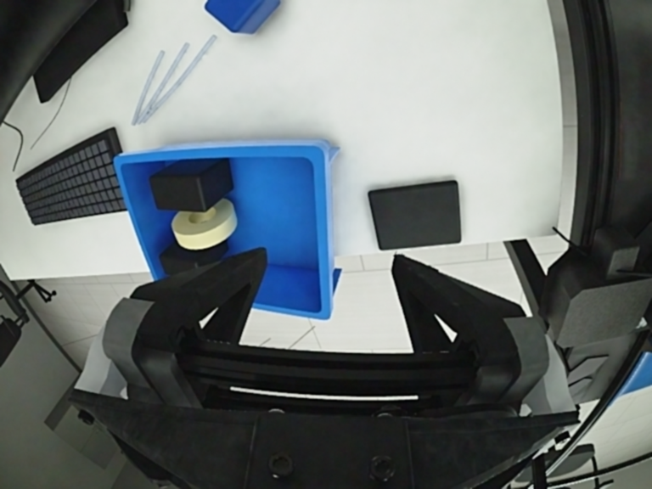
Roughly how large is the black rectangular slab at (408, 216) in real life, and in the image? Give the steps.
Physical size ≈ 8.9 cm
Edges: (372, 220), (460, 211)
Size in pixels = √((460 - 372)² + (220 - 211)²) = 88 px
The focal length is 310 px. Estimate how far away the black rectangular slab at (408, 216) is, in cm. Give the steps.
Distance from the camera = focal length · physical size / size in pixels = 310 · 8.9 / 88 = 31.4 cm
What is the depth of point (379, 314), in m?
1.369
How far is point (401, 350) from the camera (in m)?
1.467
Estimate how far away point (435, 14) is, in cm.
19.9
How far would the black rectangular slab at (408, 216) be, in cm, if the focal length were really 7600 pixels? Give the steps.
Distance from the camera = focal length · physical size / size in pixels = 7600 · 8.9 / 88 = 768.6 cm
